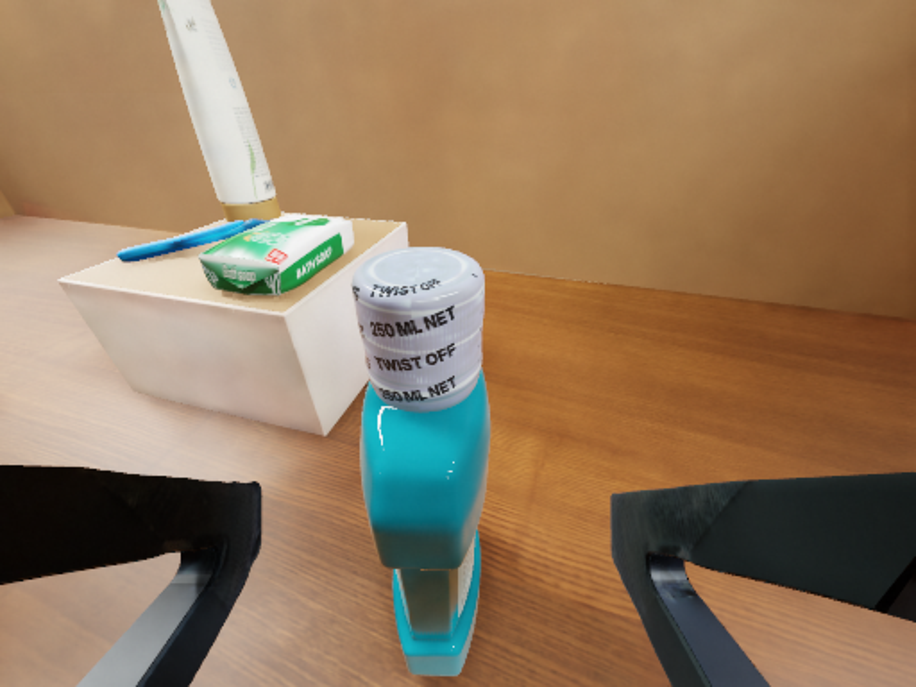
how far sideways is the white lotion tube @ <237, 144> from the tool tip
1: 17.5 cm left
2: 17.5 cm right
1
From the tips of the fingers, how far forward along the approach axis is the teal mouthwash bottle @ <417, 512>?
1.0 cm
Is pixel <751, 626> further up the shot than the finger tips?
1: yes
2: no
2
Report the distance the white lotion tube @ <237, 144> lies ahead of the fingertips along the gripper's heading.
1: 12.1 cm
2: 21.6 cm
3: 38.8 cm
2
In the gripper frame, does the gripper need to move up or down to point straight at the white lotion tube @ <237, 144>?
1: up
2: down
1
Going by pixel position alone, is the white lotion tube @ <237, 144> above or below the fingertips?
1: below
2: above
2
